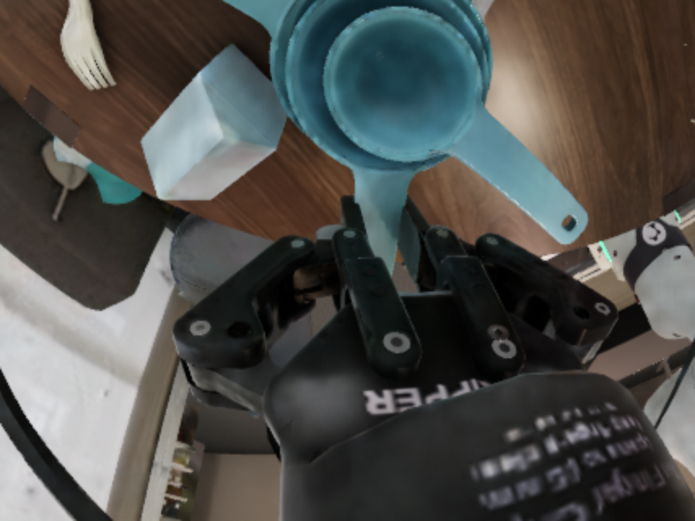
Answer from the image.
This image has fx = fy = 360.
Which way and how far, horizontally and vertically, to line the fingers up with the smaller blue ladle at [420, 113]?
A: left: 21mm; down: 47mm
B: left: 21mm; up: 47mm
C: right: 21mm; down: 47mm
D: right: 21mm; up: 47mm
D
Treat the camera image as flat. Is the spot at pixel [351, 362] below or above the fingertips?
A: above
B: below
B
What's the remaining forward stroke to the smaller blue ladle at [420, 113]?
9mm
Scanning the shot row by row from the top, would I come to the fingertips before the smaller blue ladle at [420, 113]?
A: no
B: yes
A
